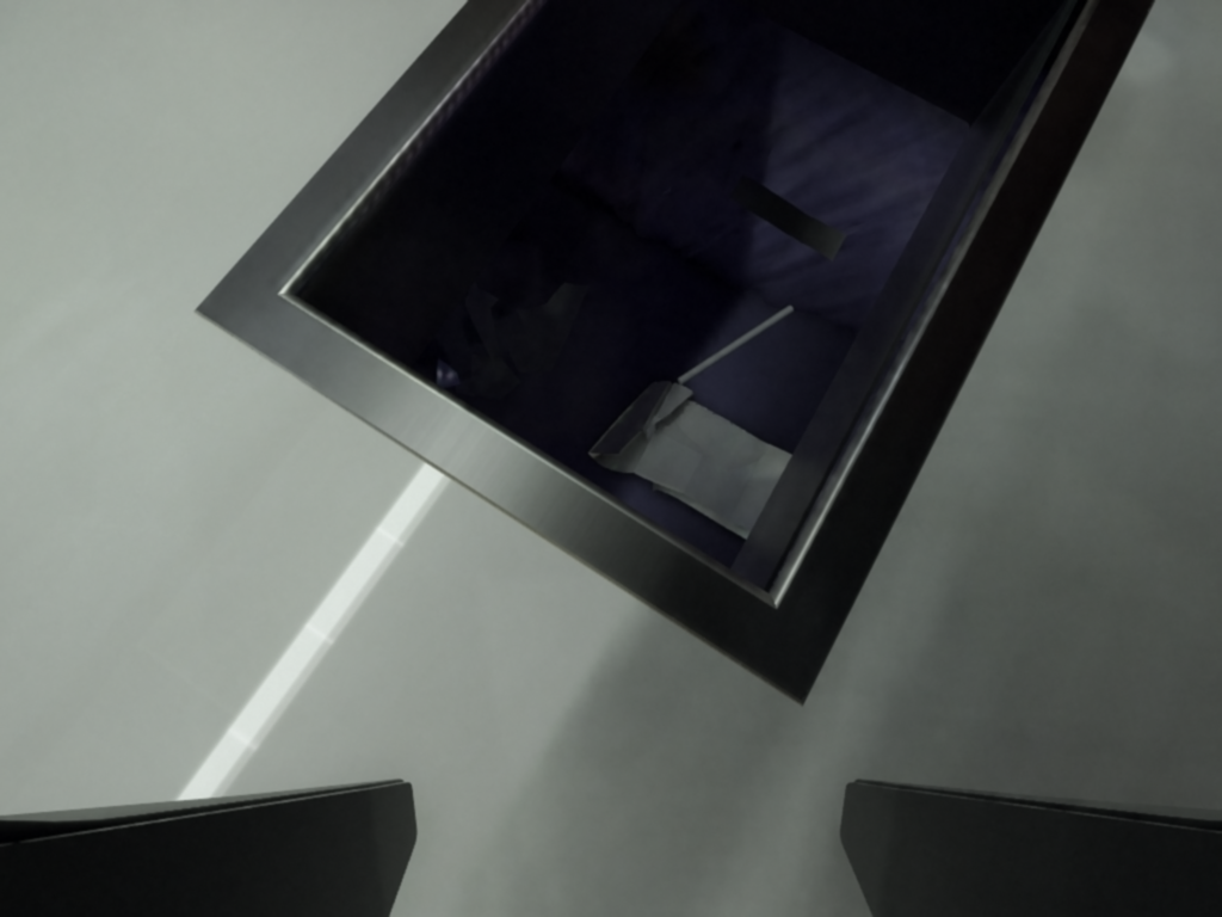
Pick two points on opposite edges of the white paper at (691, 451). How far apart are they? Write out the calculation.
True size ≈ 8.9 cm
Endpoints: (668, 494), (713, 411)
Apparent size = √((713 − 668)² + (494 − 411)²) = 94 px
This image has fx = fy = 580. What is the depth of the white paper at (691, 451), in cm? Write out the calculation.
Distance from the camera = focal length × true size ÷ apparent size = 580 × 8.9 ÷ 94 = 54.9 cm
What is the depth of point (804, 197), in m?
0.44
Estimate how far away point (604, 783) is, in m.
0.13
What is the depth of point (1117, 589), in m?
0.15
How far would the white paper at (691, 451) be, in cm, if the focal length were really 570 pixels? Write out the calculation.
Distance from the camera = focal length × true size ÷ apparent size = 570 × 8.9 ÷ 94 = 54.0 cm
